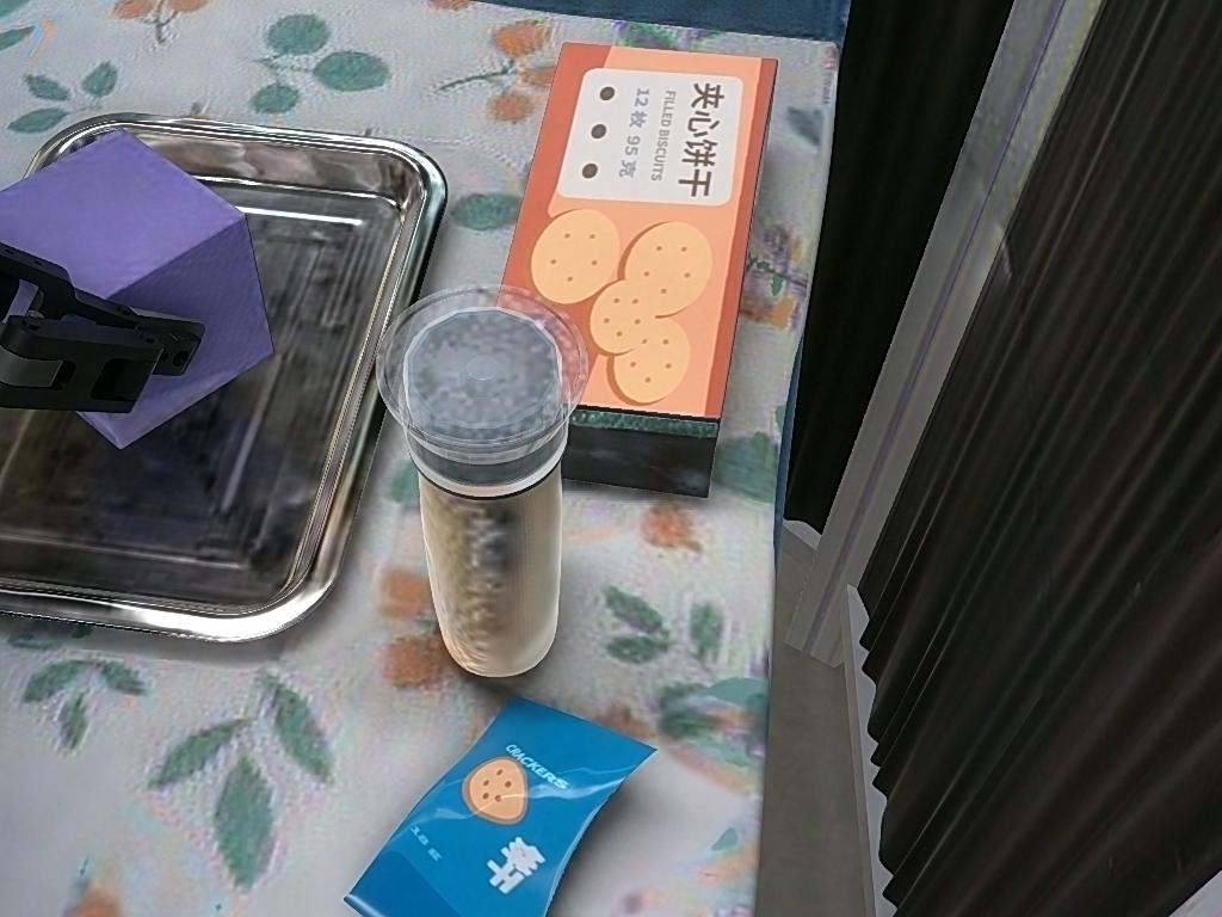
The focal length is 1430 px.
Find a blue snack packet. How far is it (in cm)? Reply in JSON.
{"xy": [486, 817], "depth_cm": 45.3}
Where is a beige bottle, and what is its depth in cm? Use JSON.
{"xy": [470, 558], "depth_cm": 43.2}
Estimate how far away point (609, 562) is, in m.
0.534
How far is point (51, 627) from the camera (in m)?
0.516
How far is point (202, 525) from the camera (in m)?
0.539
